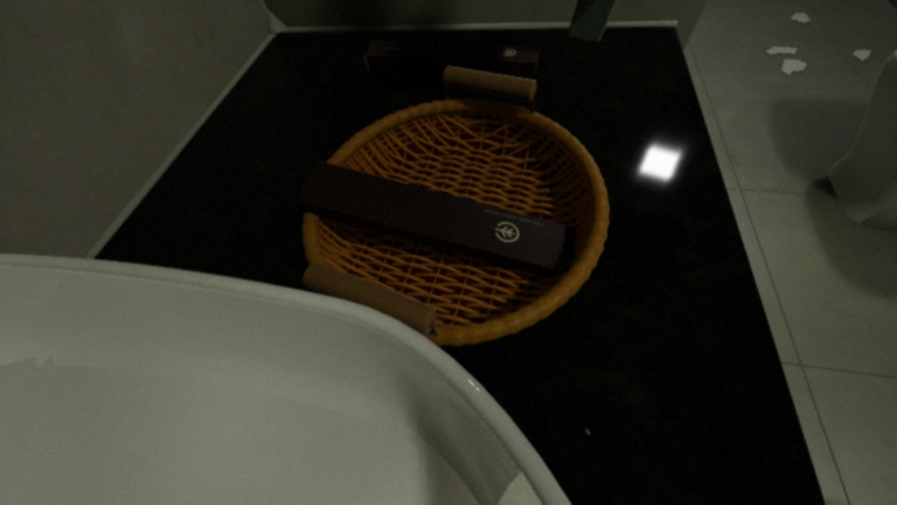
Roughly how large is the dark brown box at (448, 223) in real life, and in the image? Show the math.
Actual span ~ 18.9 cm
Opposite edges: (303, 185), (574, 256)
Span in pixels = sqrt((574 - 303)**2 + (256 - 185)**2) = 280 px
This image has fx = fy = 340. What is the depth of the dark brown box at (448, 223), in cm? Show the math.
Depth = focal length * actual span / span in pixels = 340 * 18.9 / 280 = 22.9 cm
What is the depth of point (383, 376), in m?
0.125
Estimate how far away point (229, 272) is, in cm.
27.2
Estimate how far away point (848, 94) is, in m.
1.380
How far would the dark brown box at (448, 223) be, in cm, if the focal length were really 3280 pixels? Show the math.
Depth = focal length * actual span / span in pixels = 3280 * 18.9 / 280 = 221.4 cm
